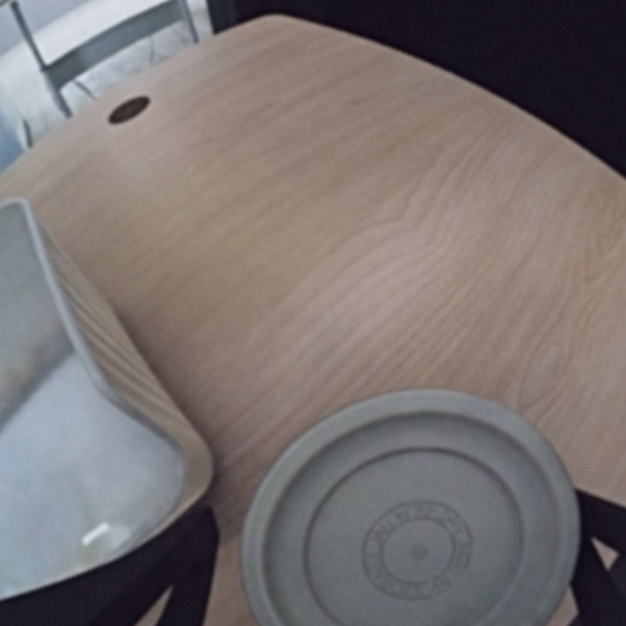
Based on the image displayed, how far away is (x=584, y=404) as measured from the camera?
0.478 feet

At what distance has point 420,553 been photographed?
6.8 centimetres

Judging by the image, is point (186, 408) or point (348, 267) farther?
point (348, 267)

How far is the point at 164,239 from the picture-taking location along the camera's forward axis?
0.211 m

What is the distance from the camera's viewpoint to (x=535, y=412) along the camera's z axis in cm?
14.9

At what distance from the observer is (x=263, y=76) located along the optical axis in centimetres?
28.8

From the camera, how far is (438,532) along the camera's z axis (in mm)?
69

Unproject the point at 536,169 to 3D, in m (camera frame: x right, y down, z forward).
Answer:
(0.166, -0.105, 0.214)

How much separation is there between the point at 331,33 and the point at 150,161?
26.8 centimetres

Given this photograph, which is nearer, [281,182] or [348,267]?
[348,267]

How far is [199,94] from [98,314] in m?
0.256

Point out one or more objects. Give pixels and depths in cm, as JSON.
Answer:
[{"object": "grey lid", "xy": [464, 531], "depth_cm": 6.8}]

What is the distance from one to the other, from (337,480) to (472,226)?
6.93 inches

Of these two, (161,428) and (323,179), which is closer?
(161,428)

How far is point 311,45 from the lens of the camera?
0.315 meters

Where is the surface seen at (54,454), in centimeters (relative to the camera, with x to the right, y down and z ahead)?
(-14.5, 8.2, 15.5)

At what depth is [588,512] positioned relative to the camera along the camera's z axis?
6.3cm
